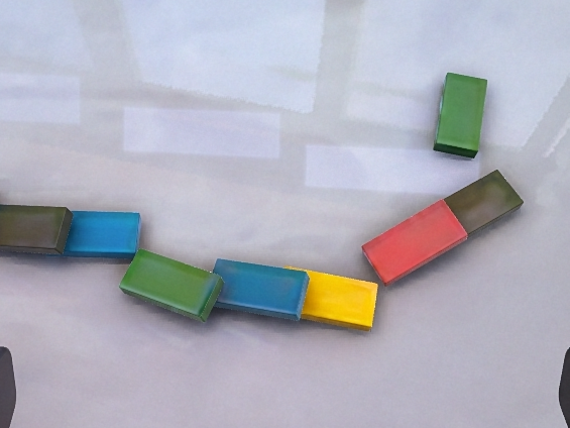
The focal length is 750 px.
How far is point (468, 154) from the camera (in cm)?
37.6
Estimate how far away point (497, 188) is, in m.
0.363
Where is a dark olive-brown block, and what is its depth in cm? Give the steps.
Position in the image: (13, 235)
Endpoints: (22, 252), (25, 205)
Size in pixels = √((25 - 22)² + (252 - 205)²) = 47 px
Physical size ≈ 2.2 cm
Depth = focal length × physical size / size in pixels = 750 × 2.2 / 47 = 35.1 cm
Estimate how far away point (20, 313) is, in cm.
34.8
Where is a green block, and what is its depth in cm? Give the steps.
Position in the image: (158, 290)
Endpoints: (163, 307), (180, 261)
Size in pixels = √((180 - 163)² + (307 - 261)²) = 49 px
Physical size ≈ 2.2 cm
Depth = focal length × physical size / size in pixels = 750 × 2.2 / 49 = 33.7 cm
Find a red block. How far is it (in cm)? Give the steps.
Position in the image: (397, 247)
Endpoints: (372, 267), (455, 218)
Size in pixels = √((455 - 372)² + (267 - 218)²) = 96 px
Physical size ≈ 4.4 cm
Depth = focal length × physical size / size in pixels = 750 × 4.4 / 96 = 34.4 cm
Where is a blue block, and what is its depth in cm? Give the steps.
Position in the image: (254, 294)
Endpoints: (255, 312), (263, 264)
Size in pixels = √((263 - 255)² + (312 - 264)²) = 49 px
Physical size ≈ 2.2 cm
Depth = focal length × physical size / size in pixels = 750 × 2.2 / 49 = 33.7 cm
